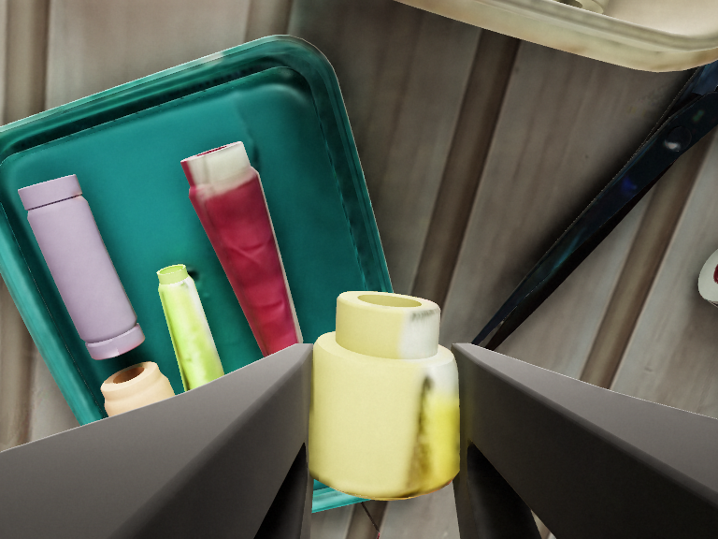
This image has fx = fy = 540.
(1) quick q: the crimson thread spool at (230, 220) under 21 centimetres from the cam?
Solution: yes
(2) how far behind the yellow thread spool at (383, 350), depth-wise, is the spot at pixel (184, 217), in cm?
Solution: approx. 7.2 centimetres
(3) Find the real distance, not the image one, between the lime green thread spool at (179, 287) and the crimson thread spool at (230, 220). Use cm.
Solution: approx. 2.5 centimetres
